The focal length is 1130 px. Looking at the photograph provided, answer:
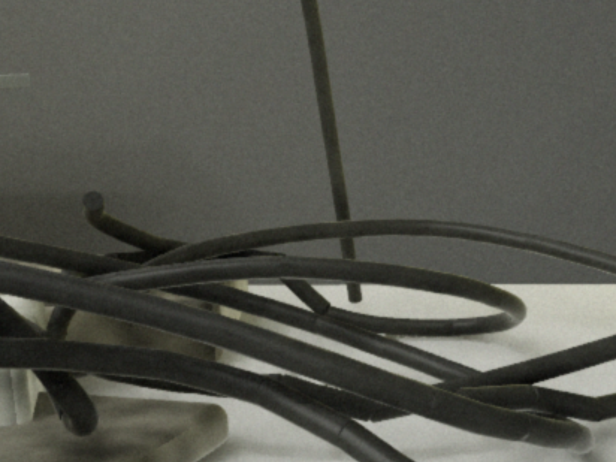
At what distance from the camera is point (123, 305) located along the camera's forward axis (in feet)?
0.50

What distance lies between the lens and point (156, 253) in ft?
0.90

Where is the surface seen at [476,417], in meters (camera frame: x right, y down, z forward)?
(0.022, 0.025, 0.147)

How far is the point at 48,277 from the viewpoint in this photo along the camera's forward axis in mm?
155

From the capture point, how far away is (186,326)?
0.500 feet

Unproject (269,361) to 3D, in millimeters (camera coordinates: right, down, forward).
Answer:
(-5, 17, 150)

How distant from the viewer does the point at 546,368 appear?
188 millimetres

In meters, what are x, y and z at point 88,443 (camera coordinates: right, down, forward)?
(-0.035, 0.034, 0.182)

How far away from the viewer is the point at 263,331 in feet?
0.50

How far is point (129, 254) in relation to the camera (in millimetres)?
268

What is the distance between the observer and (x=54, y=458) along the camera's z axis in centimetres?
17.6

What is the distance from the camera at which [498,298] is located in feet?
0.75
